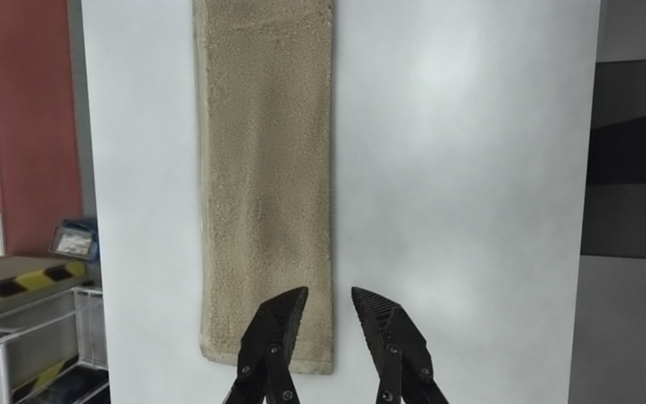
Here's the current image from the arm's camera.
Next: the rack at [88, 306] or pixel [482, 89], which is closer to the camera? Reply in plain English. Of the rack at [88, 306] and pixel [482, 89], the one in front from the camera's view is pixel [482, 89].
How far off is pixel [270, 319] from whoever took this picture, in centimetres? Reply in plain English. From the viewpoint of this photo, pixel [270, 319] is 12.3 cm away.
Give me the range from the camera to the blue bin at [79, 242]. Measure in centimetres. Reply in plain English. The estimated depth of the blue bin at [79, 242] from the camera is 121.6 cm.
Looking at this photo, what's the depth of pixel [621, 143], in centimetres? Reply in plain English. The distance between the lens and pixel [621, 143] is 43.7 cm.
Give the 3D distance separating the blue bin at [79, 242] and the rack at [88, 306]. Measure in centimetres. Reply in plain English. The real-world distance between the blue bin at [79, 242] and the rack at [88, 306] is approximately 43.5 cm.
